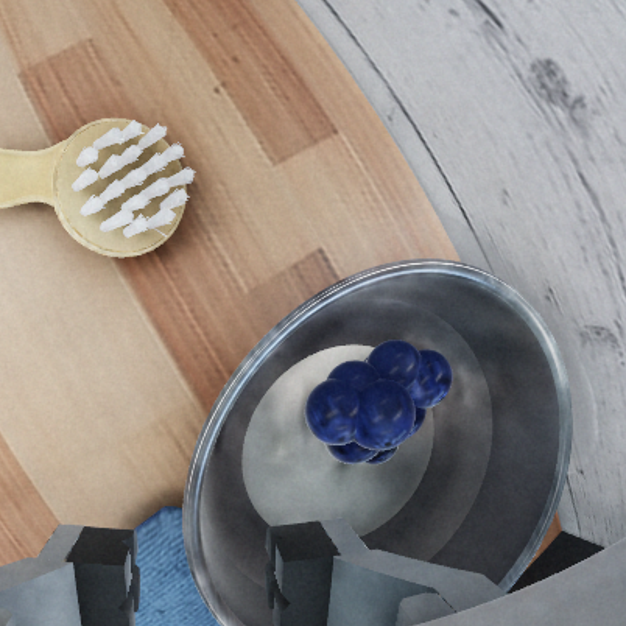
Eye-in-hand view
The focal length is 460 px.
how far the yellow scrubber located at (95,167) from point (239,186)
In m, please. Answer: ~0.047 m
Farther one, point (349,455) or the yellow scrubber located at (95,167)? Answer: point (349,455)
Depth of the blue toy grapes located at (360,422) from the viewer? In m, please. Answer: ~0.120 m
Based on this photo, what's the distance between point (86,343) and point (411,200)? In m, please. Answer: ~0.122 m
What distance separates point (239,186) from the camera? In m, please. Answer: ~0.141 m
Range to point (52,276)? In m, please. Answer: ~0.120 m
